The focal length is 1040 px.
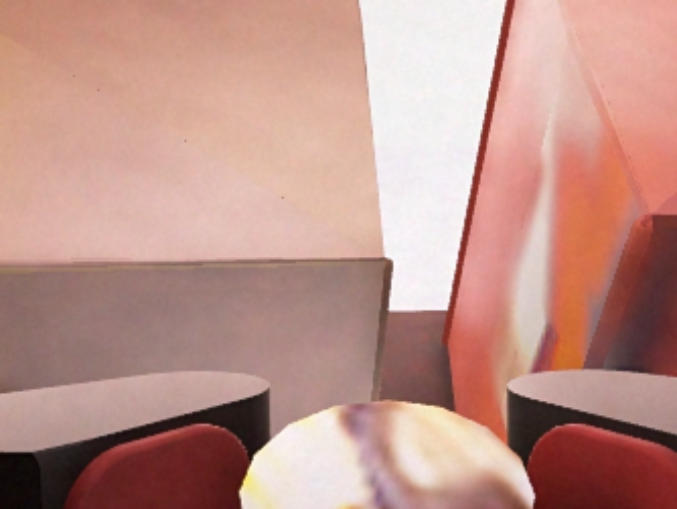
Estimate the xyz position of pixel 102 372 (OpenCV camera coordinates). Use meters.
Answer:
(-0.054, 0.027, 0.242)

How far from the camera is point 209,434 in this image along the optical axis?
13.5 centimetres

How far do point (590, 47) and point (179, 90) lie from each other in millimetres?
126

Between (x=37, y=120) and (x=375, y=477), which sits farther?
(x=37, y=120)

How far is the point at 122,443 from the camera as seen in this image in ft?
0.416

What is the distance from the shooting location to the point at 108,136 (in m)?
0.246

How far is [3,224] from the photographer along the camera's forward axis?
22.4 centimetres

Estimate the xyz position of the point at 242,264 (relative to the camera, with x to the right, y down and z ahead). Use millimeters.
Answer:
(-20, 2, 221)

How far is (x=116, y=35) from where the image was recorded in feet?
0.902

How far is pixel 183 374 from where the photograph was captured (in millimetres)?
162

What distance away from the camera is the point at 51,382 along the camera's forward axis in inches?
9.56

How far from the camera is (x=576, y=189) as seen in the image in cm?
31.1

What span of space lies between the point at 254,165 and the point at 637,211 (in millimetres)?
100

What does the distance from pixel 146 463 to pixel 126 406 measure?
0.049 feet

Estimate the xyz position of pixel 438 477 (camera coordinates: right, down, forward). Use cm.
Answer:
(1.2, 2.6, 12.0)

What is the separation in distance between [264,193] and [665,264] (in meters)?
0.110

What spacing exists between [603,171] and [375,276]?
0.312ft

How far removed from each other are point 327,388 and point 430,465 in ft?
0.434

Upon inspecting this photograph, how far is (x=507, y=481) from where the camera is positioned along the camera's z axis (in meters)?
0.120
